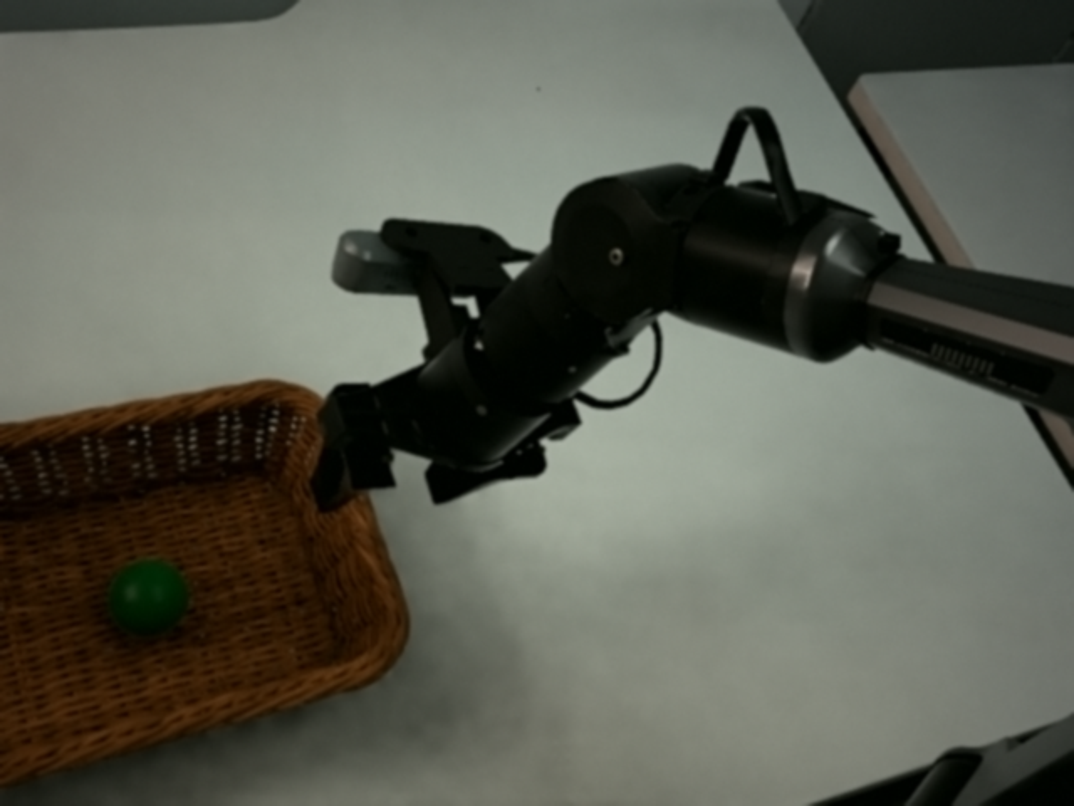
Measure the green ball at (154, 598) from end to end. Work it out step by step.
Real size: about 4.2 cm
Edge pixels: (107, 598), (189, 598)
Size in pixels = 189 - 107 = 82 px
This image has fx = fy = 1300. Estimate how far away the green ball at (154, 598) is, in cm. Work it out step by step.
Depth = focal length * real size / size in pixels = 1300 * 4.2 / 82 = 66.6 cm
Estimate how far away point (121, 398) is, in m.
0.810
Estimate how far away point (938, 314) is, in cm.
44.4
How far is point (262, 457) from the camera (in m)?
0.793
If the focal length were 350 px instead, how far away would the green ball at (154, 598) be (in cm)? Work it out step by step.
Depth = focal length * real size / size in pixels = 350 * 4.2 / 82 = 17.9 cm
